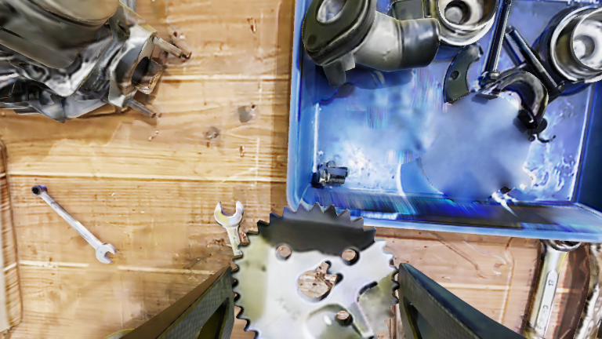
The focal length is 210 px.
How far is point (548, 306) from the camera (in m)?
0.190
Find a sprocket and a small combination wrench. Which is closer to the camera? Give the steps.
Sprocket: at (260, 258), depth ≈ 8.8 cm
Small combination wrench: at (102, 249), depth ≈ 21.2 cm
Depths: 8.8 < 21.2
Closer to the camera: sprocket
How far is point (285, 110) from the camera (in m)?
0.194
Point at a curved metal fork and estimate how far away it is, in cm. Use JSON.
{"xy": [538, 95], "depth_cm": 17.0}
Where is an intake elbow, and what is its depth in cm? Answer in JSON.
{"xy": [369, 30], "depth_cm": 12.8}
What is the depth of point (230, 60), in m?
0.193
